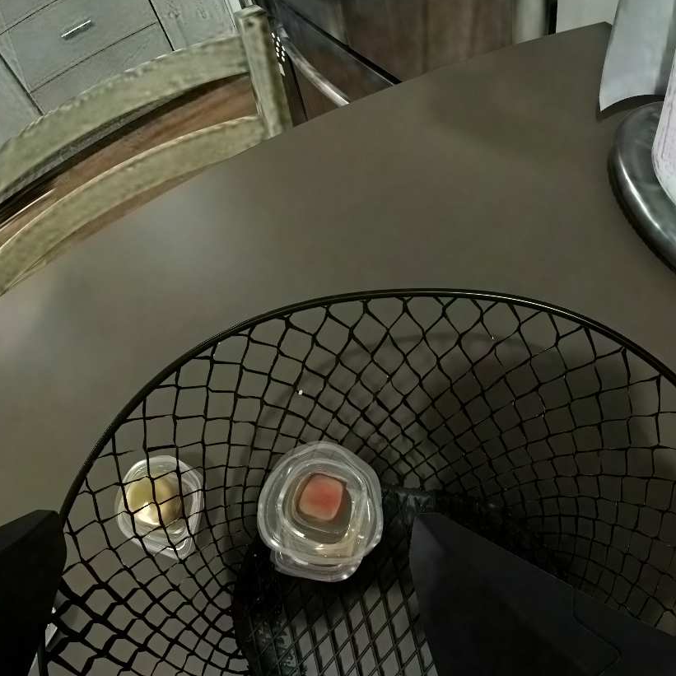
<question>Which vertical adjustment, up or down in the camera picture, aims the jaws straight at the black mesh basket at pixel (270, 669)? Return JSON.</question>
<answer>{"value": "down"}</answer>
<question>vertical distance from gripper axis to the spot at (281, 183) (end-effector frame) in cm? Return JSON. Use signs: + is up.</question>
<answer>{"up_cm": 9.0}</answer>
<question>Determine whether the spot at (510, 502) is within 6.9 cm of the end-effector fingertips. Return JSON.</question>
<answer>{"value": false}</answer>
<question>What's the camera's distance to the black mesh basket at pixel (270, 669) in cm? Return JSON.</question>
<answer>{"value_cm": 20.2}</answer>
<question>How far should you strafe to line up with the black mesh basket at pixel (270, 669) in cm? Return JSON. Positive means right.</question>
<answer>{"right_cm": 0.7}</answer>
